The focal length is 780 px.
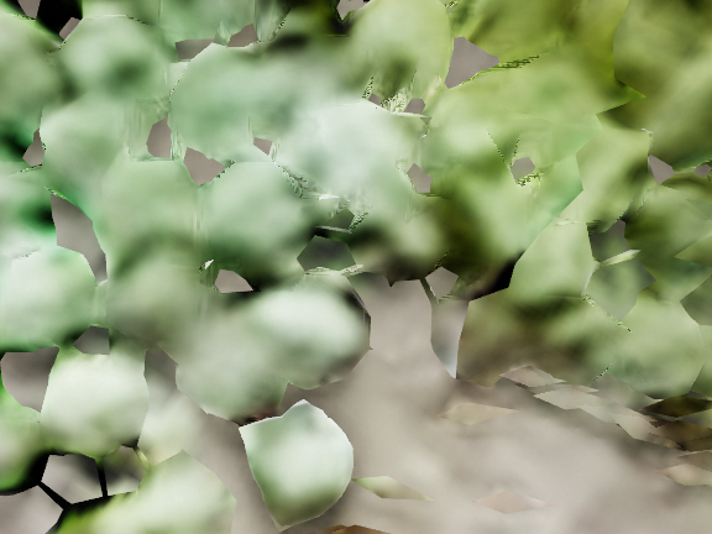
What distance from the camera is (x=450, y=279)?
94mm

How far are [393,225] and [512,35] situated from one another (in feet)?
0.09

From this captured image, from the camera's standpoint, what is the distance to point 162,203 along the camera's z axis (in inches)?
3.48

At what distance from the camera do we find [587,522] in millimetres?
92

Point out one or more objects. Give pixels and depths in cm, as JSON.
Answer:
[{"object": "green plant matter", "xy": [283, 460], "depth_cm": 8.2}]

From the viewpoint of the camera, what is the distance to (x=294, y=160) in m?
0.09

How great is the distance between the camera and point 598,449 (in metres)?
0.09

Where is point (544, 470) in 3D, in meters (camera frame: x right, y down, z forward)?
(0.022, 0.024, 0.093)

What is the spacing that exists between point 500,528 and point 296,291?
0.04 metres

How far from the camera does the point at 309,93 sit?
8.6cm

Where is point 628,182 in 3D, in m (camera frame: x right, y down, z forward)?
(0.031, -0.010, 0.088)

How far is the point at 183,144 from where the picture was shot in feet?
0.31

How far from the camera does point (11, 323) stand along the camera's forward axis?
0.293 ft
